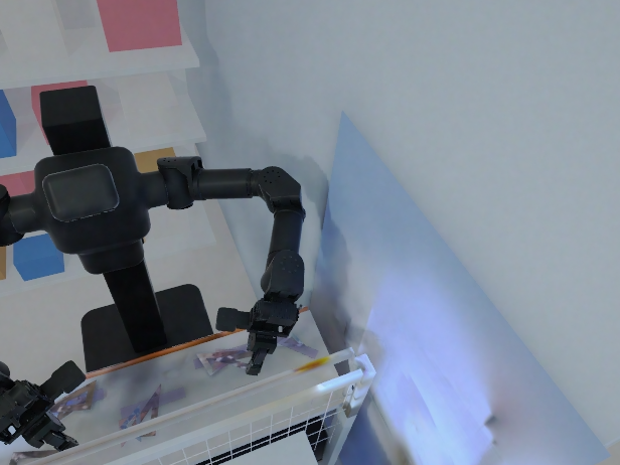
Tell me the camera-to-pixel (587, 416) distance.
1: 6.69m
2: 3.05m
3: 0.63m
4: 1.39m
3
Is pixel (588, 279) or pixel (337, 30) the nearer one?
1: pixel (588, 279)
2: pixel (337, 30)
1
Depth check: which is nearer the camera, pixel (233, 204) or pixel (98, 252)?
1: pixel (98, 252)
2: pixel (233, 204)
1
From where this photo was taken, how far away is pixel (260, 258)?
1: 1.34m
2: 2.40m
2
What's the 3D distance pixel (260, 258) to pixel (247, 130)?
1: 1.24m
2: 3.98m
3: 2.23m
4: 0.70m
4
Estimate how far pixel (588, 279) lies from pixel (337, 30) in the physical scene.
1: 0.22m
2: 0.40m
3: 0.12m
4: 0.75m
4
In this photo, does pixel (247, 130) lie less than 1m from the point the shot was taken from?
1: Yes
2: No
2
